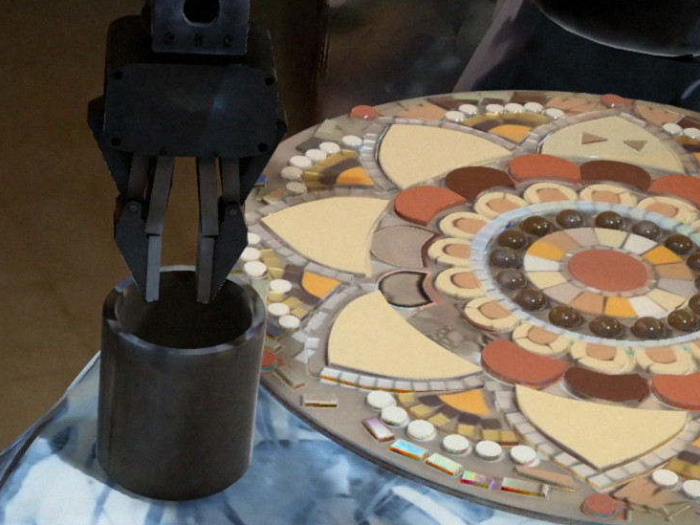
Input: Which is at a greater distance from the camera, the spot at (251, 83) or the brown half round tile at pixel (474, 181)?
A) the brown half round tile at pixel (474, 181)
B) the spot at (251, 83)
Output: A)
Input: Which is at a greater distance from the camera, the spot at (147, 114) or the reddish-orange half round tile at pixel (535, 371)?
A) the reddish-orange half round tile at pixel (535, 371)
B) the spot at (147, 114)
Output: A)
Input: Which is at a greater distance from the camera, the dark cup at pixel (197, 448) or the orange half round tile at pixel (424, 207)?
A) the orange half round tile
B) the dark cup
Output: A)
